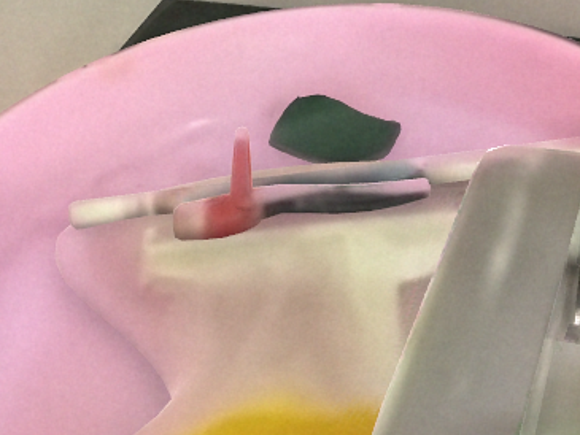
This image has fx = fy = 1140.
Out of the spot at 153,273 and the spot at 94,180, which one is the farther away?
That's the spot at 94,180.
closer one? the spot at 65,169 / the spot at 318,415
The spot at 318,415 is closest.
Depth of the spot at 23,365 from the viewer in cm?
Roughly 32.9 centimetres.
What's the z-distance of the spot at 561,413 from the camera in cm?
Close to 13.2 centimetres.
